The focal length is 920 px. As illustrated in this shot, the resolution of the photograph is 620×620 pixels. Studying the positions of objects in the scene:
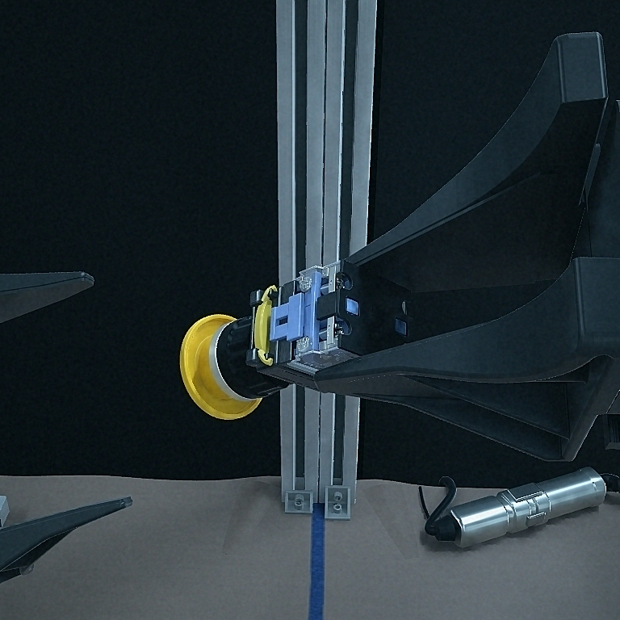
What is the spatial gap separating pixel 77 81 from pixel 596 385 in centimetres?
94.5

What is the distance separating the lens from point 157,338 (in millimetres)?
1221

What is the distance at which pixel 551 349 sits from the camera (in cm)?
20.4

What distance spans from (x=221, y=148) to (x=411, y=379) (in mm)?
855

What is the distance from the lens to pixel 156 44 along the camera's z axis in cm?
102.7

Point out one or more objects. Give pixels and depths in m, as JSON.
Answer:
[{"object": "yellow button", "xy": [332, 296], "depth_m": 0.275}]

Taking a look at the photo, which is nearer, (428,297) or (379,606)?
(379,606)

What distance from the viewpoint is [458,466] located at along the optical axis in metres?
1.33

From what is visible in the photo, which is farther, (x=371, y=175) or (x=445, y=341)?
(x=371, y=175)

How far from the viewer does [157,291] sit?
1186mm

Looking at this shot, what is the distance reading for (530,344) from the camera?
8.46 inches

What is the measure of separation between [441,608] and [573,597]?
97 mm

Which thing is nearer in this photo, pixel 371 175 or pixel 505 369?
pixel 505 369

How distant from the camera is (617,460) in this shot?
1.33 m

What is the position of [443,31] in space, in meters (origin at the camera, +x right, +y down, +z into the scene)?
(0.147, -0.307, 1.018)

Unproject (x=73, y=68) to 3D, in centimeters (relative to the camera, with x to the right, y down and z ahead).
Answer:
(-26.7, -27.3, 104.2)

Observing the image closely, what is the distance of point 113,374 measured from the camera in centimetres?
125.2

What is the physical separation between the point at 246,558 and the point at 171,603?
68 mm
